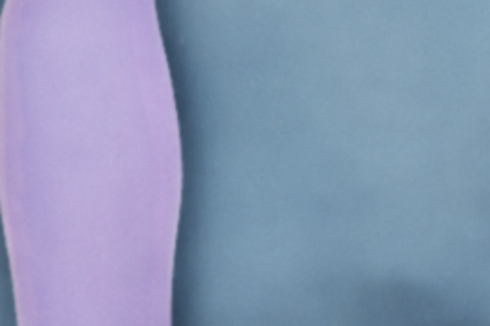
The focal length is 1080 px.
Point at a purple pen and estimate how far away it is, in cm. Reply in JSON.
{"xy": [65, 71], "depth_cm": 8.1}
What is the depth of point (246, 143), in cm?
9.9
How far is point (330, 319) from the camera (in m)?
0.108
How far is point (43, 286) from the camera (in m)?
0.091
